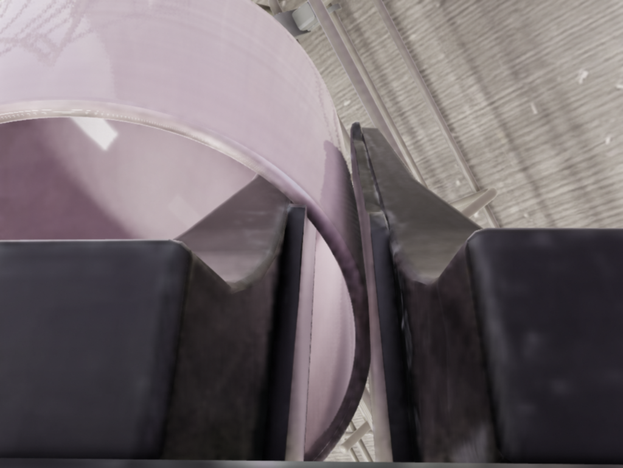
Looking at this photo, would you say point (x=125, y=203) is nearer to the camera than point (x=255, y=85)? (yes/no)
no
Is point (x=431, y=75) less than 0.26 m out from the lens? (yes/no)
no
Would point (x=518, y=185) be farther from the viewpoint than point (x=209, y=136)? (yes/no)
yes
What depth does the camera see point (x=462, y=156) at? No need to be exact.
0.30 m
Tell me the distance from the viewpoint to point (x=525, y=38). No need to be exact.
0.30 m
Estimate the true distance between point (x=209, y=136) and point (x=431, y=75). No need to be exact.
0.26 m
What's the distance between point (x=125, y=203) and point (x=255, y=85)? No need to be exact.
0.08 m
